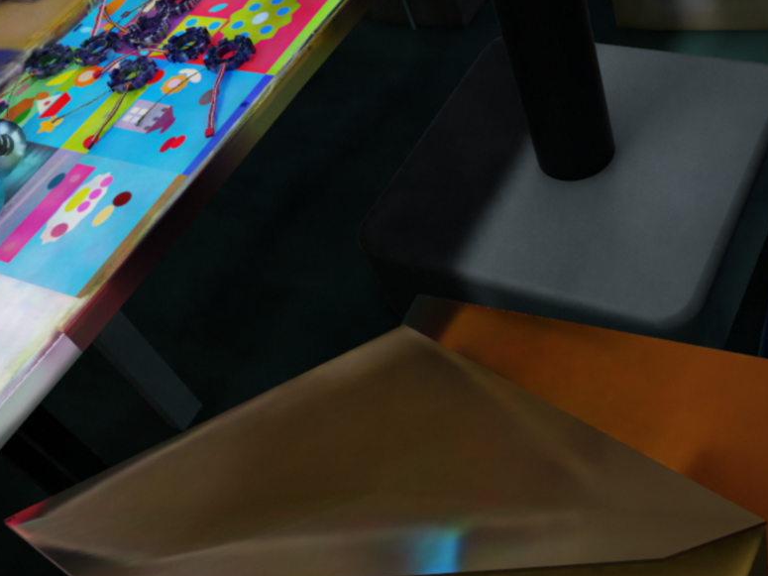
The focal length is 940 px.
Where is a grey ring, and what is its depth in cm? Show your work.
Pixel: (11, 161)
Endpoints: (0, 118), (0, 170)
Size in the image = 170 - 118 = 52 px
Actual size ≈ 6.0 cm
Depth = focal length · actual size / size in the image = 940 · 6.0 / 52 = 108.5 cm
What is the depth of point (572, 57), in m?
1.33
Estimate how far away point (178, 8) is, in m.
1.26
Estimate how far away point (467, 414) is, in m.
0.87
